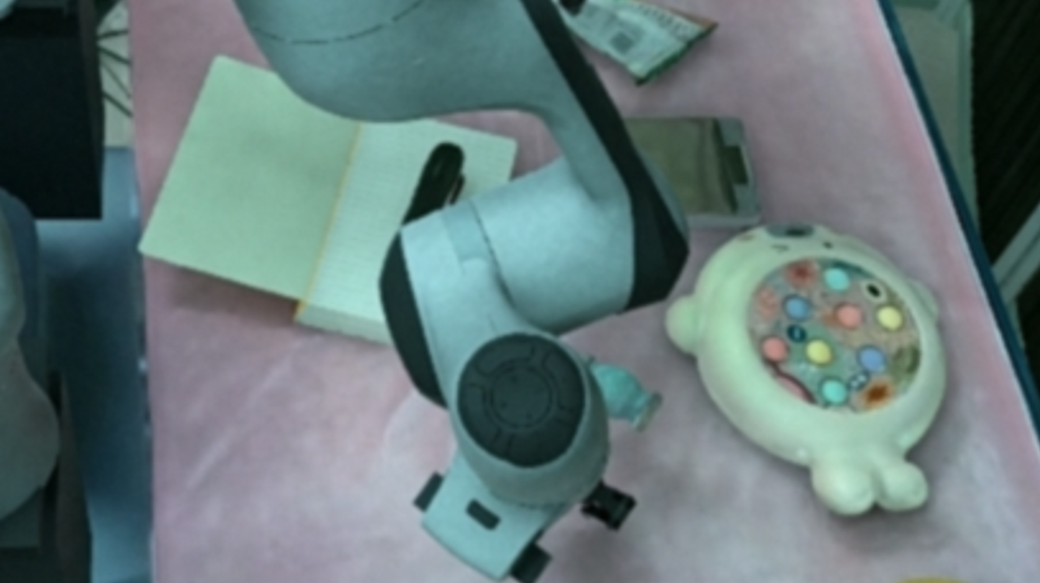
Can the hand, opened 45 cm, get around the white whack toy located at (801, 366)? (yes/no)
yes
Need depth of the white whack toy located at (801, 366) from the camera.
128 cm
